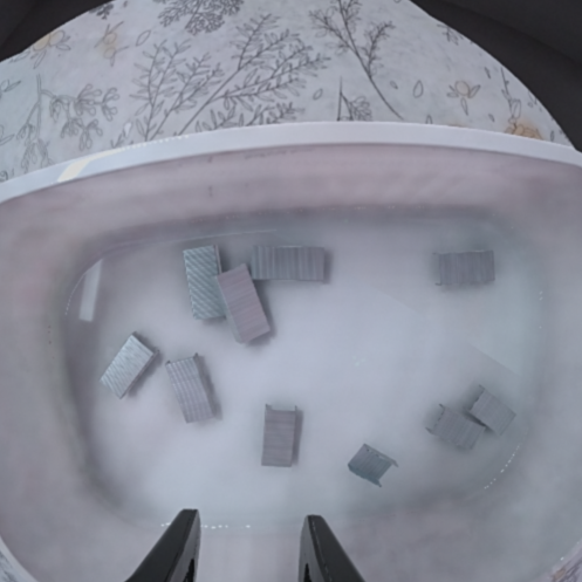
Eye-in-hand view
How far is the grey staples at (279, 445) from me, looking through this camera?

It's 13.9 centimeters away.

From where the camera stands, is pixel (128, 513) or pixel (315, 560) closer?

Looks like pixel (315, 560).

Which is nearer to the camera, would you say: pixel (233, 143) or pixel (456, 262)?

The nearer one is pixel (233, 143).

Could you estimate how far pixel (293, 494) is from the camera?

Roughly 14.8 centimeters.

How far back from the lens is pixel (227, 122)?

I'd estimate 13.6 centimeters.

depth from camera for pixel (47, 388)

13.0 centimeters, roughly.

